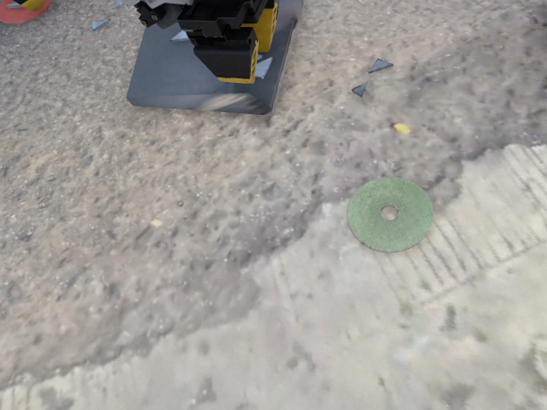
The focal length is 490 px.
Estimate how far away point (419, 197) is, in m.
0.460
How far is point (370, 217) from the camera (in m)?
0.456
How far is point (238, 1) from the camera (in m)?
0.448
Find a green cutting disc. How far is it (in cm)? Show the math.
Position in the image: (412, 198)
Endpoints: (346, 215), (432, 215)
Size in the image = 432 - 346 = 86 px
Actual size ≈ 8.0 cm
Distance = focal length · actual size / size in the image = 490 · 8.0 / 86 = 45.6 cm
